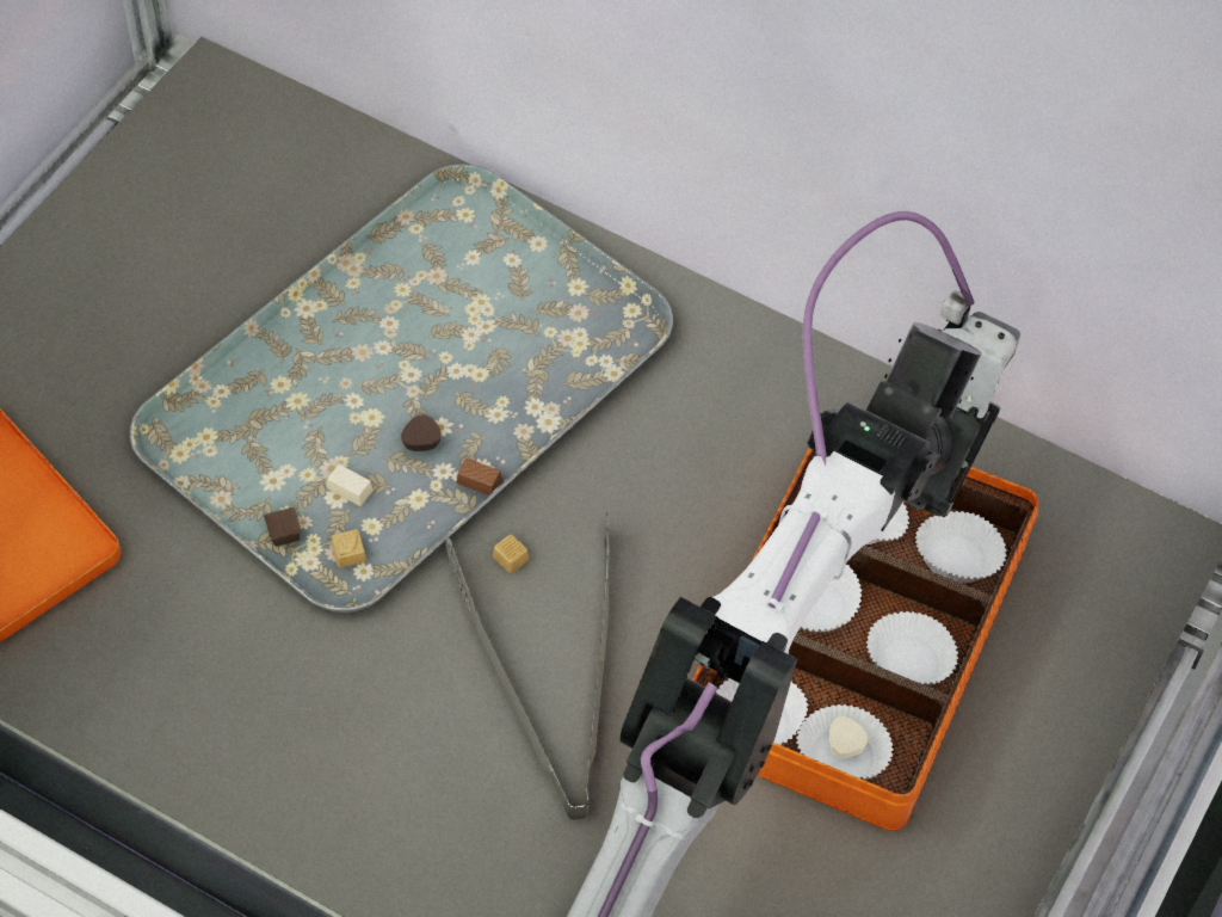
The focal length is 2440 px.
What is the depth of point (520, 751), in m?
1.992
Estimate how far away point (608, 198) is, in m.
2.267
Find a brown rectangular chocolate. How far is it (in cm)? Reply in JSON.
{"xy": [474, 477], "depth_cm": 211.2}
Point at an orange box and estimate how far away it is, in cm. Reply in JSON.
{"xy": [804, 771], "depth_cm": 194.5}
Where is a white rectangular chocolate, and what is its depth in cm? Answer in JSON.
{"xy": [349, 486], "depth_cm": 210.4}
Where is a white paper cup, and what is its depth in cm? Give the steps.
Pixel: (981, 553)
Opposite edges: (922, 558), (1001, 534)
Apparent span = √((1001 - 922)² + (558 - 534)²) = 83 px
True span ≈ 7.0 cm
Depth = focal length × true span / apparent span = 2440 × 7.0 / 83 = 205.8 cm
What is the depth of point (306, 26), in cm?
231.4
